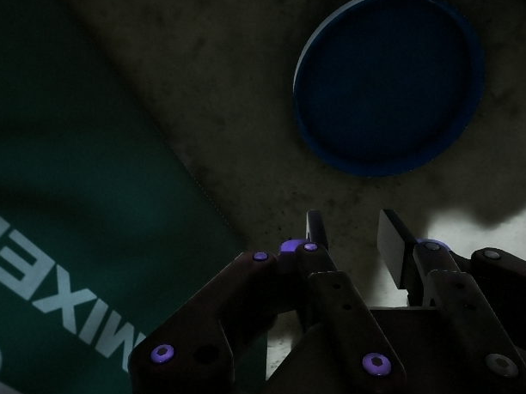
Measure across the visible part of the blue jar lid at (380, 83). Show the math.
Actual size ≈ 9.7 cm
Edge pixels: (293, 83), (483, 83)
Apparent size = 483 - 293 = 190 px
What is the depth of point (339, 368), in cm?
7.4
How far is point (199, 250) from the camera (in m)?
0.196
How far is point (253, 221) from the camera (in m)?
0.243
